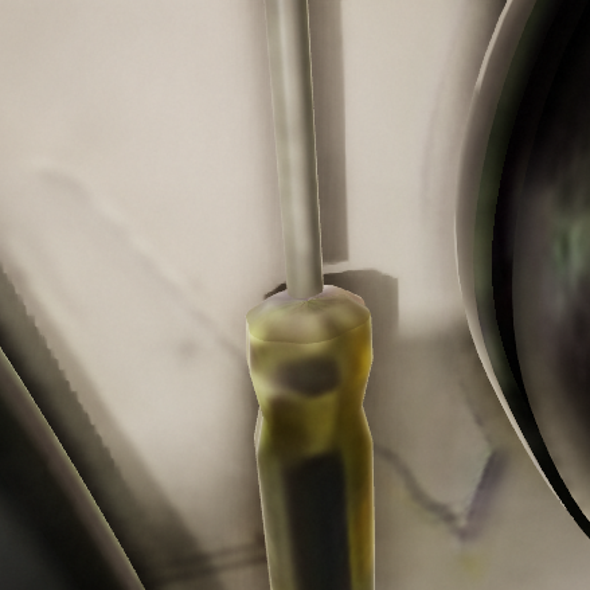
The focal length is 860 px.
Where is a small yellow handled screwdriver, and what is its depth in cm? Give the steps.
Position in the image: (293, 453)
Edges: (247, 360), (372, 359)
Size in pixels = √((372 − 247)² + (360 − 359)²) = 125 px
Actual size ≈ 1.9 cm
Depth = focal length × actual size ÷ size in pixels = 860 × 1.9 ÷ 125 = 13.1 cm
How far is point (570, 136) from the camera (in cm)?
10.7
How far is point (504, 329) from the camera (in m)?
0.13
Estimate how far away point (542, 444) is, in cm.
13.7
